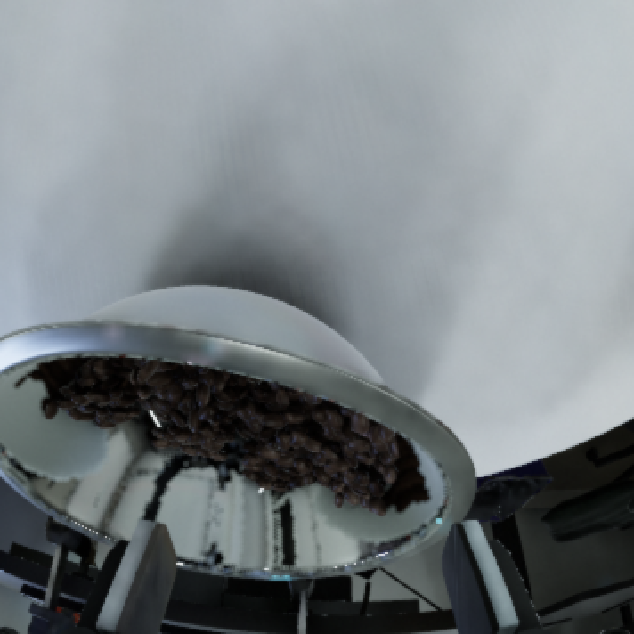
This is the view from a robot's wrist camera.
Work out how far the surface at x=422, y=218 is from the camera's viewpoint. 148 millimeters
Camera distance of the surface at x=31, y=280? 168 millimeters
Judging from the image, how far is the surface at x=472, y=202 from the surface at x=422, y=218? 20 millimeters
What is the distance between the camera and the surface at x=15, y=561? 256 millimeters
